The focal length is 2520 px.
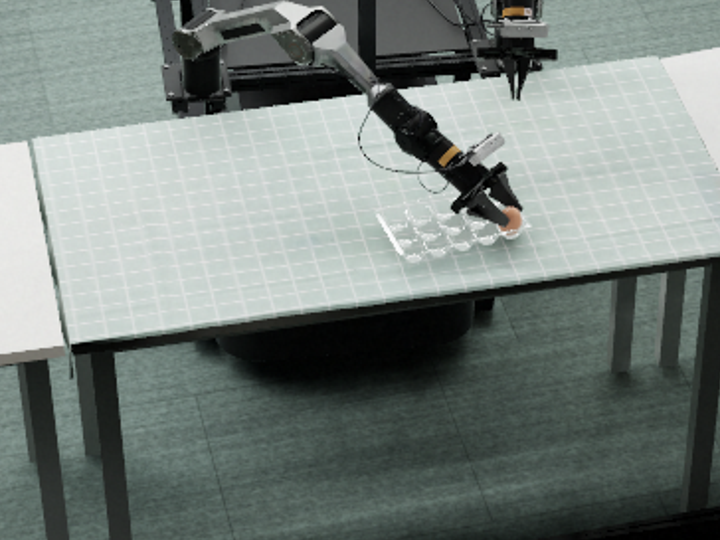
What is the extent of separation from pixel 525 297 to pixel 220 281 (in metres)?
1.261

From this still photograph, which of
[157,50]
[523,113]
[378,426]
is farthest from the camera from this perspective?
[157,50]

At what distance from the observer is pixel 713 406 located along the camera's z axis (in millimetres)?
4669

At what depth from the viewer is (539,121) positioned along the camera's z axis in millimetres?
4668

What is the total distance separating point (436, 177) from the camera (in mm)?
4545

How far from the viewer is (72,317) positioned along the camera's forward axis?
13.970 feet

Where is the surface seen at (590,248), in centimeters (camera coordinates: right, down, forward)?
(40.2, -3.8, 438.5)

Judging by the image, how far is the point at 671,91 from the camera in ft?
15.543

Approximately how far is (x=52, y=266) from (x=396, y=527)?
0.923m

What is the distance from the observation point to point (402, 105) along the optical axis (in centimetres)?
440.3

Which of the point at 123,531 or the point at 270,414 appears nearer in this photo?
the point at 123,531

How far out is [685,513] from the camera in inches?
189.85

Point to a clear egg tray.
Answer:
(414,240)

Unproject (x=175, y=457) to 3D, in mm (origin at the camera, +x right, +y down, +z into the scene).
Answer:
(-372, 378, 5068)

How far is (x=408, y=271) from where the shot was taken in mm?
4344

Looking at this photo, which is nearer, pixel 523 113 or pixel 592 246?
pixel 592 246

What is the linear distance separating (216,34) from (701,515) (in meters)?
1.306

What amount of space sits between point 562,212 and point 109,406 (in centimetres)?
86.8
